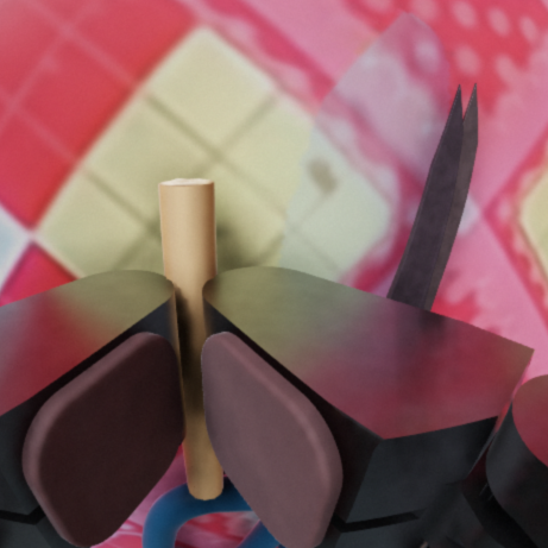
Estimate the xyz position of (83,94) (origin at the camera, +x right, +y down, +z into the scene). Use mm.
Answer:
(-38, -37, 62)

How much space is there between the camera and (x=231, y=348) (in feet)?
0.158

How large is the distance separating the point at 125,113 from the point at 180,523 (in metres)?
0.117

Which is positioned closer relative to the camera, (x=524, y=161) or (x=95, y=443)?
(x=95, y=443)

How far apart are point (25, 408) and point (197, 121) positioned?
0.197 ft

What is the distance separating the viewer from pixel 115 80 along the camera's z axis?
6.2 centimetres

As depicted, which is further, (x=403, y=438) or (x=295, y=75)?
(x=295, y=75)

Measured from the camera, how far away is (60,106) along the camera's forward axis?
0.062 metres

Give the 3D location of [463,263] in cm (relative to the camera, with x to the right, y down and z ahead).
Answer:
(5.1, -0.2, 9.1)

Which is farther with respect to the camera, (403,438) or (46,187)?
(46,187)

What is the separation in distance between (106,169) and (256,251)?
0.037 m

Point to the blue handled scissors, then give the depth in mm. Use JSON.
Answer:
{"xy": [417, 271], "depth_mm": 80}

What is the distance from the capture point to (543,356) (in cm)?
11.4

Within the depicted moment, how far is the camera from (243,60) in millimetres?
65

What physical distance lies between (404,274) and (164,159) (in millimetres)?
57

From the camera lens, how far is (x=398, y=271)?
0.079 m

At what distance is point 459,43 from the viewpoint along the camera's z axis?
0.229 feet

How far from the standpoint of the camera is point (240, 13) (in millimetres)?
61
